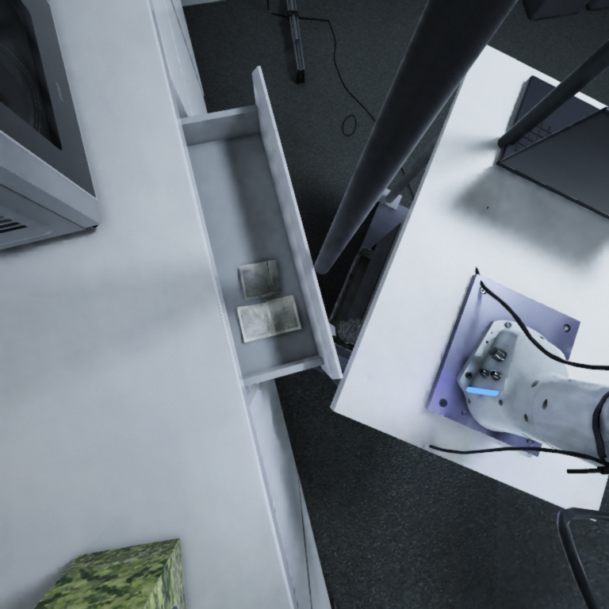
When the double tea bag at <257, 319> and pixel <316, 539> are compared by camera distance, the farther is pixel <316, 539>.
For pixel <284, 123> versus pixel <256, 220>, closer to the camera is pixel <256, 220>.
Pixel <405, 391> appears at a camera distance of 0.586 m.
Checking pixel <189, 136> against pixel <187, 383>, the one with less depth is pixel <187, 383>.
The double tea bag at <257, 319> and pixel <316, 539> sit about 1.189 m from each other.
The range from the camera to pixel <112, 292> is 0.421 m.
